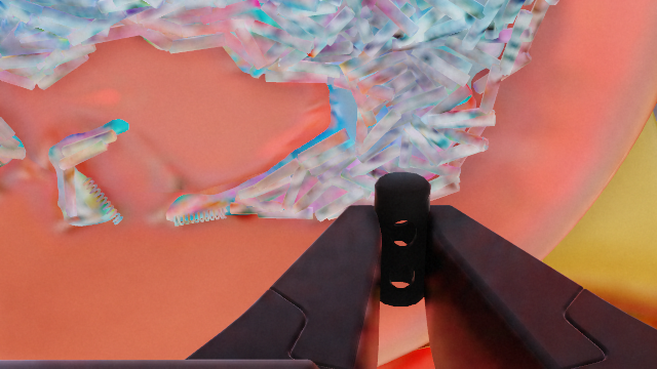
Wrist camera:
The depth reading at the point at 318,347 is seven centimetres.
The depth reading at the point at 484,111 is fifteen centimetres.
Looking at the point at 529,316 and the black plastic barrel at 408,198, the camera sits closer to the point at 529,316.
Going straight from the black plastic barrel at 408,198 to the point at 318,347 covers four centimetres.
